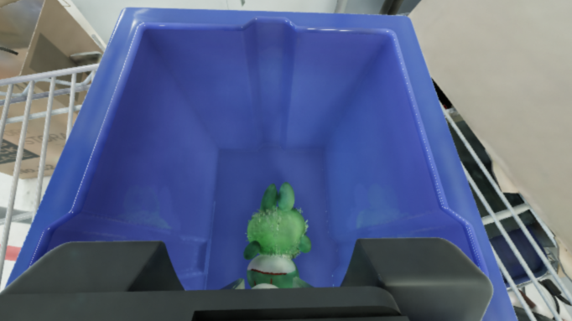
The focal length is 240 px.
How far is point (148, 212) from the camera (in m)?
0.106
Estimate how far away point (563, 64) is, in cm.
19.6
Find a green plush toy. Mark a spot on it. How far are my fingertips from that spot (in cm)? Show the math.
Where the fingertips would meet: pixel (268, 284), depth ~ 14.2 cm
Green plush toy: pixel (275, 244), depth ~ 15.8 cm
Forward = object depth - fingertip depth = 15.8 - 14.2 = 1.6 cm
Right of the fingertips ~ 0.3 cm
Down from the fingertips ~ -1.7 cm
Total distance = sqrt(forward**2 + right**2 + down**2) = sqrt(1.6**2 + 0.3**2 + (-1.7)**2) = 2.4 cm
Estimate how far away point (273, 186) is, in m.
0.179
